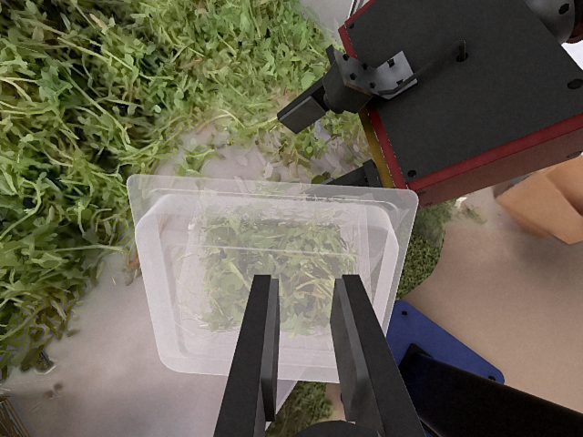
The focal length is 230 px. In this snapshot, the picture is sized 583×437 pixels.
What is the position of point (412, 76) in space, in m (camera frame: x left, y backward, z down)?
(-0.068, -0.132, -0.080)

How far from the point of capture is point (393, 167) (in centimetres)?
13.7

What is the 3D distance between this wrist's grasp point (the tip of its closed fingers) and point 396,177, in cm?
8.8

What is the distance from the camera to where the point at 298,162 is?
240 mm

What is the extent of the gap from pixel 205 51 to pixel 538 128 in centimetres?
31.8

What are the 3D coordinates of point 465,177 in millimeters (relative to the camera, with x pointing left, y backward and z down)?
(-92, -123, -21)

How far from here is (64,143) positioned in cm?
21.2

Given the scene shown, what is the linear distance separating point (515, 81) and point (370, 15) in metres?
0.110

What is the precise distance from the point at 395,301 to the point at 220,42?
3.106ft

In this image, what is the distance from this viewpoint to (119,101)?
0.237 m

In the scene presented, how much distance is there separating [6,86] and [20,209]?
0.101 meters

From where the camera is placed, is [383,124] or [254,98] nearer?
[383,124]

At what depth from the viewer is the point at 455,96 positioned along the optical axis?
0.125 m

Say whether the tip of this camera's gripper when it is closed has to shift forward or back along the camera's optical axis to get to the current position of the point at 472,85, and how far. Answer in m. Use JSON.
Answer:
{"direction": "forward", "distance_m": 0.022}

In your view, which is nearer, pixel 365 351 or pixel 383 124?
pixel 365 351

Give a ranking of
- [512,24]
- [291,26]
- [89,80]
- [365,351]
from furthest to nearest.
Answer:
[291,26] → [89,80] → [512,24] → [365,351]

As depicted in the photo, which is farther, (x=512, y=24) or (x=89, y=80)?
(x=89, y=80)

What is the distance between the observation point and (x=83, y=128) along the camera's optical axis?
21.7 cm

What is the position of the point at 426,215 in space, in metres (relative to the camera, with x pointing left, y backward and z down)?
(-0.595, -1.028, -0.014)

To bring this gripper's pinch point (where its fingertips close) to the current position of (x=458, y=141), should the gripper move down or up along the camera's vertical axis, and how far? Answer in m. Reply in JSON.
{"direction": "up", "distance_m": 0.074}

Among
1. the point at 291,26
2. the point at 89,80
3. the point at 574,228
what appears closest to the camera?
the point at 89,80

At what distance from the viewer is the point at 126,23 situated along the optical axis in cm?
28.9

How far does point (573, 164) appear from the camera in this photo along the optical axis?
0.877 m

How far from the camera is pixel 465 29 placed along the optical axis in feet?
0.417

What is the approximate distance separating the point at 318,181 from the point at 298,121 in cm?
6.0

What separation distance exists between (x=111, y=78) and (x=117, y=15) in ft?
0.347

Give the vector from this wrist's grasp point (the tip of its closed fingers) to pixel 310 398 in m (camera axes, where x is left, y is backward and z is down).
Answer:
(-0.058, -0.697, 0.578)
